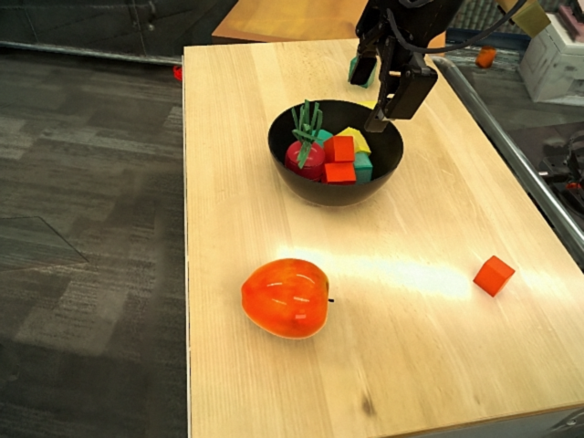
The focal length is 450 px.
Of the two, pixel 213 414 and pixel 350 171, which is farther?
pixel 350 171

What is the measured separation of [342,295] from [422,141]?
0.304 metres

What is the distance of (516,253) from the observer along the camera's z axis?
0.538 metres

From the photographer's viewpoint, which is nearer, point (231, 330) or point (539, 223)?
point (231, 330)

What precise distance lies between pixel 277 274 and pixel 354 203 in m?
0.183

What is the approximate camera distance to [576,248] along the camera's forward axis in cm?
58.5

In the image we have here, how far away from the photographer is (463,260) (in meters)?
0.527

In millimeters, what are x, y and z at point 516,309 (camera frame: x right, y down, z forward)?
(243, 98, 486)

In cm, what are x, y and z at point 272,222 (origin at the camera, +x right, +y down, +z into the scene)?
(-2.4, 0.4, 55.5)

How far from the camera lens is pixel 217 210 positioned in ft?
1.853

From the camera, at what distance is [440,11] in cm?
38.5

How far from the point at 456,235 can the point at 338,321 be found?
0.643ft

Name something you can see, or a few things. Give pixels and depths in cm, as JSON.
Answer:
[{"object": "orange block", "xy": [340, 154], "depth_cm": 55.6}, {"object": "toy fruit", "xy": [272, 286], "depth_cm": 41.0}, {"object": "red toy vegetable", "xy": [304, 148], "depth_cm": 51.9}]

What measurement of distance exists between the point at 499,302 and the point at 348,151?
246 mm

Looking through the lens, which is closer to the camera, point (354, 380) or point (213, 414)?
point (213, 414)

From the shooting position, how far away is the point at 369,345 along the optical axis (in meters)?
0.452

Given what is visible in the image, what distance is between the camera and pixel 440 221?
0.567 metres

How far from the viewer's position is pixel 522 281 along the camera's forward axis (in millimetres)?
511
